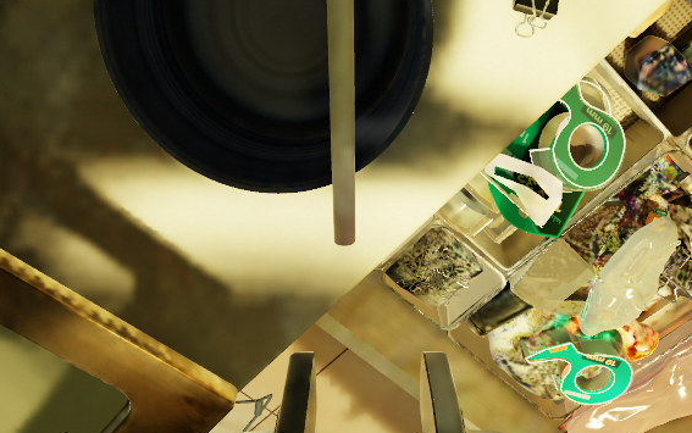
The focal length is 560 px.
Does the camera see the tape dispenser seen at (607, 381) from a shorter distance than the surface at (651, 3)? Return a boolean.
False
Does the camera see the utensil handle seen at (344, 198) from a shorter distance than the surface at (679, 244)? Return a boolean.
True
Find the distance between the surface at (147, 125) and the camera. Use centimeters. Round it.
It's 20 cm away.
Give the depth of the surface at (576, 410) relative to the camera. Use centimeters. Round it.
That's 49 cm.
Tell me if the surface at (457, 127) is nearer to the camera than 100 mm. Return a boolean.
False
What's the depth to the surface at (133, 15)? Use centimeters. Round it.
About 20 cm.
